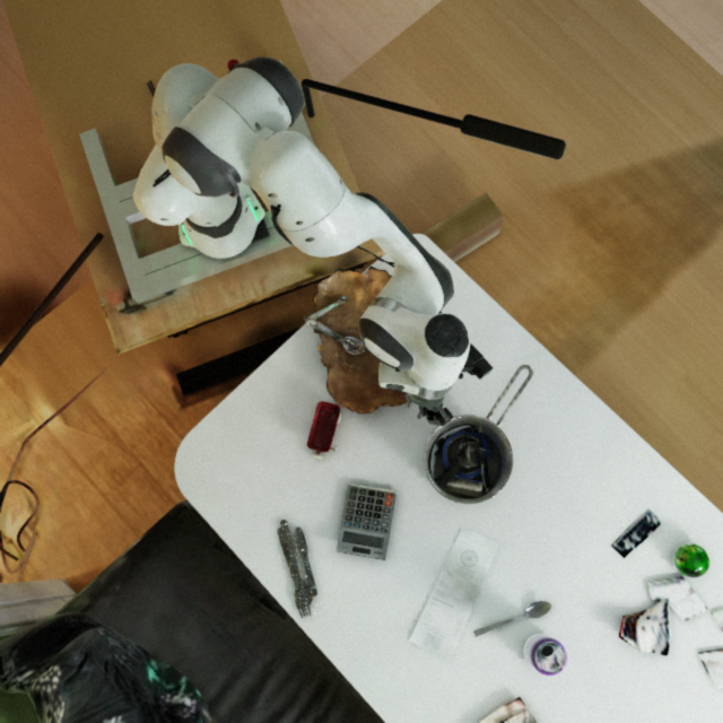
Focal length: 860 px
the white paper sheet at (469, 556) size along longest axis: 0.8 feet
distance camera to the white folded wrapper at (693, 607): 5.4 feet
the steel pot at (505, 464) range from camera: 5.4 feet
the grey calculator tip-to-tip length: 0.5 feet
